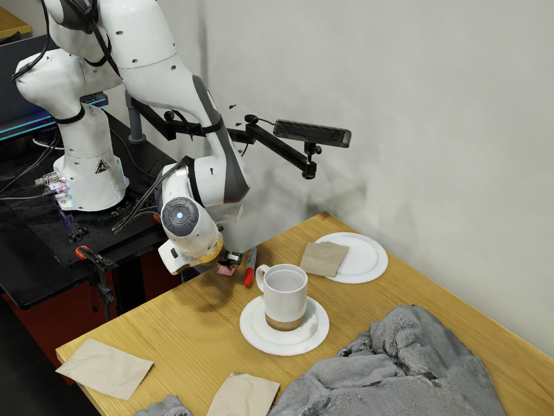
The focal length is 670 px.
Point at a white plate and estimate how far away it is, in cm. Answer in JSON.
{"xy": [367, 259], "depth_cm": 158.5}
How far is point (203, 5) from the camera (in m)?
1.900
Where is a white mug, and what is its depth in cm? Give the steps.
Location: (287, 296)
Opposite edges: (281, 263), (281, 331)
Size in pixels = 331 - 263 = 68 px
Real size ~ 13.9 cm
Depth = focal length * real size / size in pixels = 670 * 13.9 / 68 = 137.0 cm
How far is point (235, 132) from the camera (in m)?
1.705
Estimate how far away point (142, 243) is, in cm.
162.2
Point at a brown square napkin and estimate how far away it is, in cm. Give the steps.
Location: (320, 258)
Opposite edges: (303, 254), (341, 262)
Size in pixels = sqrt((341 - 303)**2 + (262 - 254)**2) = 39 px
Real size ~ 9.2 cm
Depth = focal length * real size / size in pixels = 670 * 9.2 / 39 = 158.1 cm
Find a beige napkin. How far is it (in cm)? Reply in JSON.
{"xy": [119, 374], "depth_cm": 130.2}
